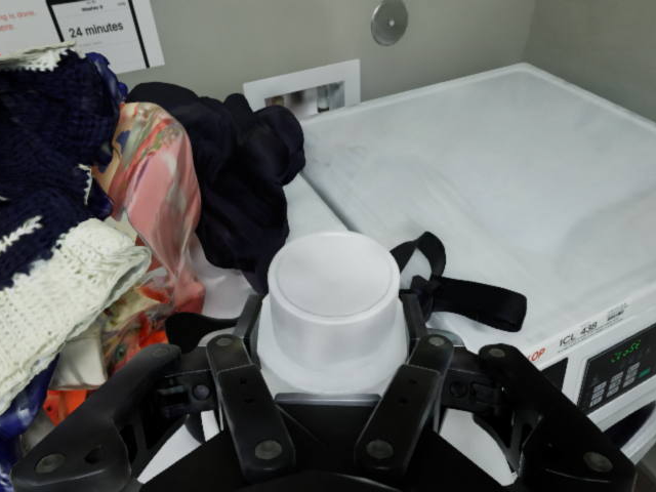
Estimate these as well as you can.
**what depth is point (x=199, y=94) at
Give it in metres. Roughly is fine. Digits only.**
1.00

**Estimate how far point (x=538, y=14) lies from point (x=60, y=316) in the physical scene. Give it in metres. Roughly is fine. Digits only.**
1.35

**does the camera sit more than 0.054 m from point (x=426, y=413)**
yes

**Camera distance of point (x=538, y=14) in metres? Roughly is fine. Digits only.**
1.28

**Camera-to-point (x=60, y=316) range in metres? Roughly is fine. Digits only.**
0.39

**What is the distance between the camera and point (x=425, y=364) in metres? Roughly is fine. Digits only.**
0.15

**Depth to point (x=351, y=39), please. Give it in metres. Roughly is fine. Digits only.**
1.09

